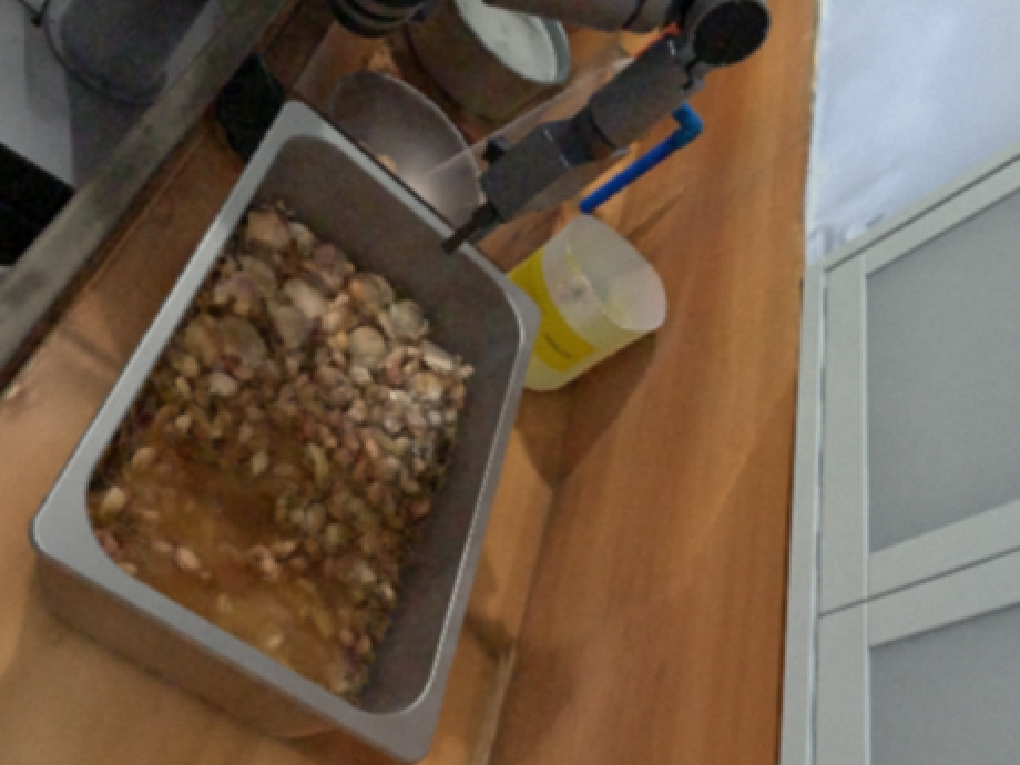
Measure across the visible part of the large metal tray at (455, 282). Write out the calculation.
Physical size ≈ 32.5 cm
Edges: (142, 335), (483, 543)
Size in pixels = sqrt((483 - 142)^2 + (543 - 335)^2) = 399 px
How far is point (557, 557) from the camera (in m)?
1.124
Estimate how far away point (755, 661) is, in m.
0.808
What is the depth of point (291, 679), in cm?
72.5
